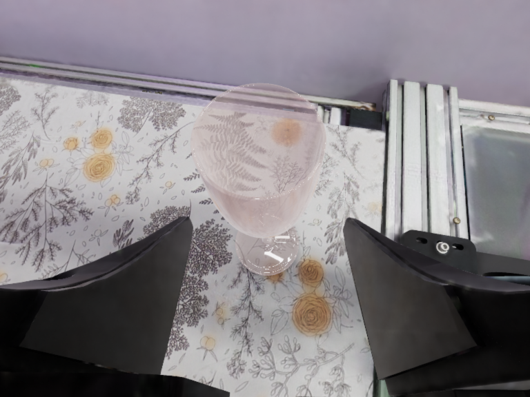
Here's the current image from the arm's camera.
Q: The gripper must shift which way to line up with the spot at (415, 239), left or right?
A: Right, that's it.
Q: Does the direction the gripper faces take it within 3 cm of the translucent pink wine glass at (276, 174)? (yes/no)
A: yes
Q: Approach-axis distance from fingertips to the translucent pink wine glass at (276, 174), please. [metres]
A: 0.042 m ahead.
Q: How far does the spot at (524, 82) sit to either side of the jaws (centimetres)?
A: About 32.4 cm to the right.
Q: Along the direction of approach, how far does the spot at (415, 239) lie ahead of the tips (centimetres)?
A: That'd be 5.6 cm.
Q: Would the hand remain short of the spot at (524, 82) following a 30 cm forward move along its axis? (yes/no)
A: no
